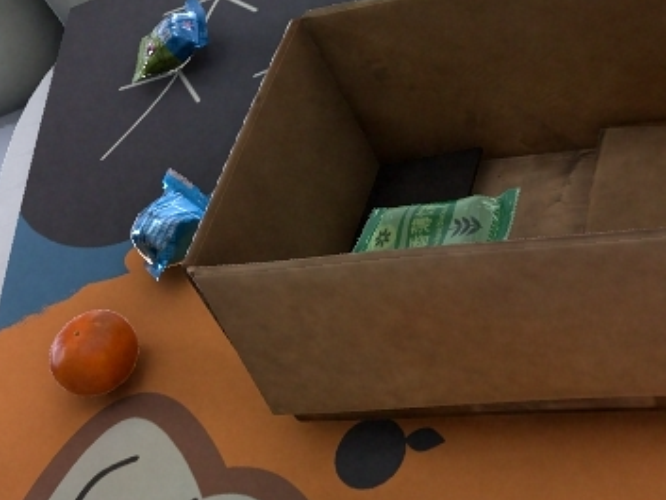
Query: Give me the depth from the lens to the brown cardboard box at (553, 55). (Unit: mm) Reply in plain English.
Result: Maybe 535 millimetres.
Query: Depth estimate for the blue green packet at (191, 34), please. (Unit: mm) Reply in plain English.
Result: It's roughly 751 millimetres from the lens.
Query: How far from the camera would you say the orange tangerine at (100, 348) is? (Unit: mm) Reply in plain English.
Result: Roughly 577 millimetres from the viewpoint.
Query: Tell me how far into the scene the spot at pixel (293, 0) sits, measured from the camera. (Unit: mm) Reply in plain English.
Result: Maybe 772 millimetres.
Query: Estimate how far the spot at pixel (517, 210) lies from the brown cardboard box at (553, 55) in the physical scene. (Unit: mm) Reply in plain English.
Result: Just about 69 millimetres.
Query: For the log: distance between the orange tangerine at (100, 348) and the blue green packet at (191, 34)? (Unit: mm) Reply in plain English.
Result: ~244 millimetres
